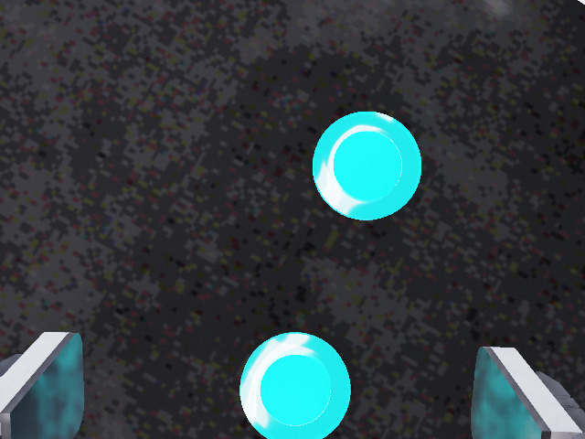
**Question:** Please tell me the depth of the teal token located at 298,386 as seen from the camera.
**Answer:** 171 mm

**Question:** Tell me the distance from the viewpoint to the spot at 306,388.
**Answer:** 171 mm

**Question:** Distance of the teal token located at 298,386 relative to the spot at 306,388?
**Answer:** 2 mm

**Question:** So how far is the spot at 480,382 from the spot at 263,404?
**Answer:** 57 mm

